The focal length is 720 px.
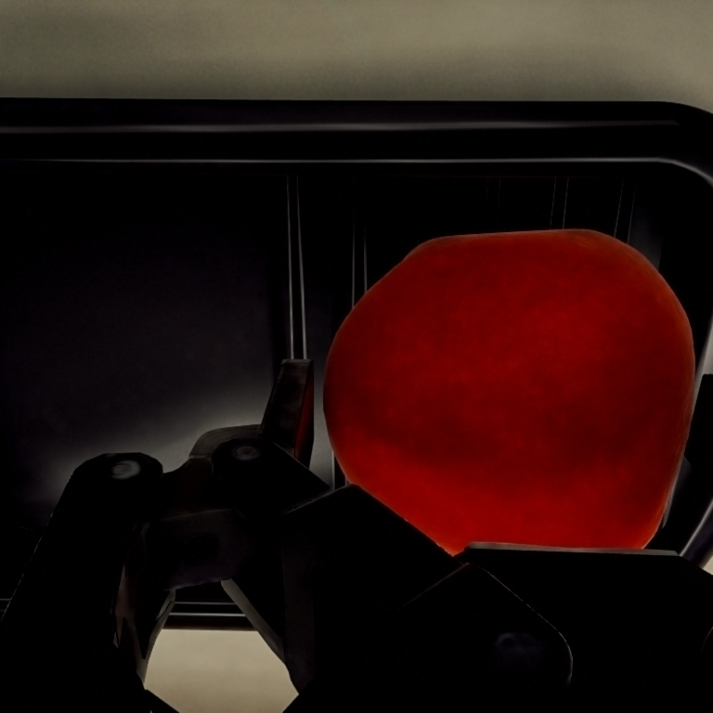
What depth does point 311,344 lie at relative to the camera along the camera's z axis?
207mm

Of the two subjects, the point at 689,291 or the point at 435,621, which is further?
the point at 689,291

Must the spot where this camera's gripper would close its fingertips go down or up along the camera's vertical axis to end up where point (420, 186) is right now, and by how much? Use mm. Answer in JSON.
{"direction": "up", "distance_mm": 50}

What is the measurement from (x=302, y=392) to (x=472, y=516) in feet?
0.133

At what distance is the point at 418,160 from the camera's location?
15.6 centimetres

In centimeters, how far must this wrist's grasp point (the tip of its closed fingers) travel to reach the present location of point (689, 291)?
5.7

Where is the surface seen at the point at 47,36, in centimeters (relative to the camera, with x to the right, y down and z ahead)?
(-7.7, -7.9, 17.8)

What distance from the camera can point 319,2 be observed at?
17.3 centimetres

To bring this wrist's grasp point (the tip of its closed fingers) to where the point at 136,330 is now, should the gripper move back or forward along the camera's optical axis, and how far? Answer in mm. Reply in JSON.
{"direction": "forward", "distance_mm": 33}

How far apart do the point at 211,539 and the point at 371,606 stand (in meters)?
0.039

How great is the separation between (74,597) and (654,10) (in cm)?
17.6

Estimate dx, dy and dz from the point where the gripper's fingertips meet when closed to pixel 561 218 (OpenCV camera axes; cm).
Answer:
(2.1, -4.3, 1.6)

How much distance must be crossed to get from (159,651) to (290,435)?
0.575 feet

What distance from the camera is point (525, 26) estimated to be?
0.570 ft

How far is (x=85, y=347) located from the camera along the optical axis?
0.210 meters

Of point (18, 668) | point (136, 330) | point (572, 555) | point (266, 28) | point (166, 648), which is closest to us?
point (18, 668)

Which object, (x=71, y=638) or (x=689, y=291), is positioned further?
(x=689, y=291)

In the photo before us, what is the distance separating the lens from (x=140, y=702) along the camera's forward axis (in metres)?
0.074

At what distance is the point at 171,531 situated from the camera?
112mm

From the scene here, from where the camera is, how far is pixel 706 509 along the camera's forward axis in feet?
0.629

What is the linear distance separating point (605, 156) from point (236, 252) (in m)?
0.098

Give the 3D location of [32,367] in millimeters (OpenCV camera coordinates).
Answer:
(-97, 3, 213)

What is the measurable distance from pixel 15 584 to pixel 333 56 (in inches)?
6.98

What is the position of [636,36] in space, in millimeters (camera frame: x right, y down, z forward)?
(68, -78, 174)

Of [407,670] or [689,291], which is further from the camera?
[689,291]

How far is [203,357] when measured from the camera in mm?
210

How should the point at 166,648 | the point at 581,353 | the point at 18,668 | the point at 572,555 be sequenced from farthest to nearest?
the point at 166,648, the point at 581,353, the point at 572,555, the point at 18,668
